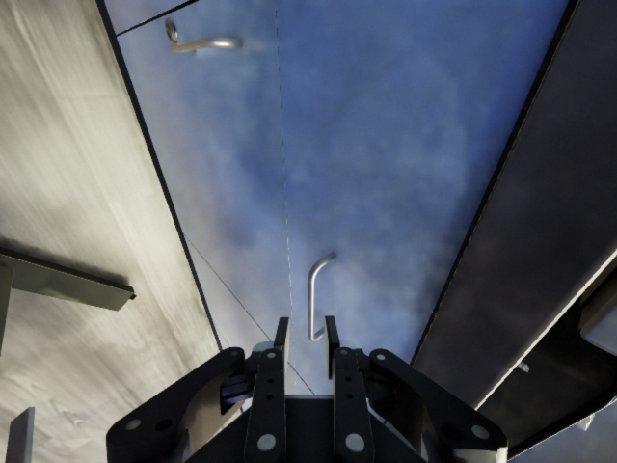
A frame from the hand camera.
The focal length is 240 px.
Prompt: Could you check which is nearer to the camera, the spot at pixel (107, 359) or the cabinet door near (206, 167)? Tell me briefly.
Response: The cabinet door near (206, 167).

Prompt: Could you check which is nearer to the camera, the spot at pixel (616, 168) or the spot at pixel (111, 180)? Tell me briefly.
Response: The spot at pixel (616, 168).

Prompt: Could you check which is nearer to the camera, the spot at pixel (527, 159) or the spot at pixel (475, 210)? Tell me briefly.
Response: The spot at pixel (527, 159).

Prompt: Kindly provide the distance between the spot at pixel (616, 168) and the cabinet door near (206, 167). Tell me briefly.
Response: Straight line: 40.2 centimetres.

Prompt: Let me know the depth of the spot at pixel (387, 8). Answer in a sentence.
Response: I'd estimate 11.3 centimetres.

